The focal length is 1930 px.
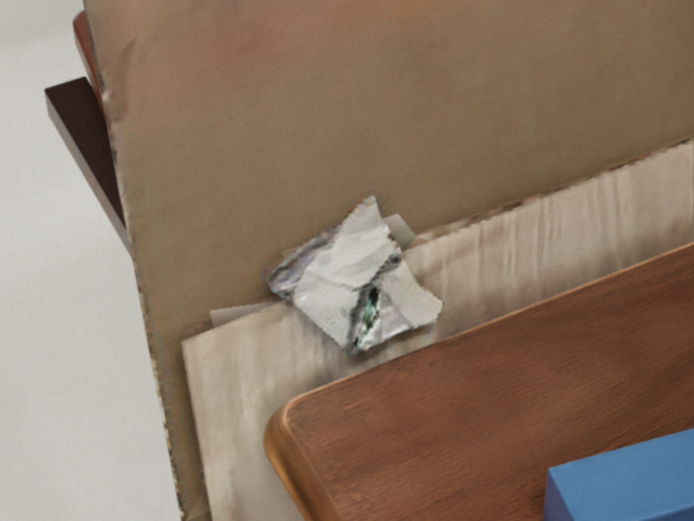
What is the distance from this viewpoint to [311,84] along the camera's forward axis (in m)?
0.645

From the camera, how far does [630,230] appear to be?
2.431 ft

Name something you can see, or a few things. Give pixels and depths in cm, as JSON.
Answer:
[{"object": "blue arch block", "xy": [674, 470], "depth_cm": 62.1}, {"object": "crumpled tape", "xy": [361, 316], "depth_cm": 68.9}]

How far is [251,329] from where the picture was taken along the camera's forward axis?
26.66 inches

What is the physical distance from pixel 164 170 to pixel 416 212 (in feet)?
0.336

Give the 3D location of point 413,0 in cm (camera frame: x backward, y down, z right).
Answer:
(-64.6, -8.7, 2.2)

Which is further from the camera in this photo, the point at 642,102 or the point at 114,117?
the point at 642,102

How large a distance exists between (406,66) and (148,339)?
130 mm

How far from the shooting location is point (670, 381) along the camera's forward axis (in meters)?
0.686

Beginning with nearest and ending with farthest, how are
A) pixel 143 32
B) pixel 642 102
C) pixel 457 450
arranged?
pixel 143 32
pixel 457 450
pixel 642 102

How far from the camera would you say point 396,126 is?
26.36 inches

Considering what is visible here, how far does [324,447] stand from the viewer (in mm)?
666

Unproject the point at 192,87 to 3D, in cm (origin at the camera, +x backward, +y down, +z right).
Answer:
(-62.6, -5.6, -5.0)

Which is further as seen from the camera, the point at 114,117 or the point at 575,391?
the point at 575,391

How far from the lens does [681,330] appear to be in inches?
27.65

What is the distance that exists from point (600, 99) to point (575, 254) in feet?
0.212

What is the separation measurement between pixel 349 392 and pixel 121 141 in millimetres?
127

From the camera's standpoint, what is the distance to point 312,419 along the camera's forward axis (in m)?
0.675
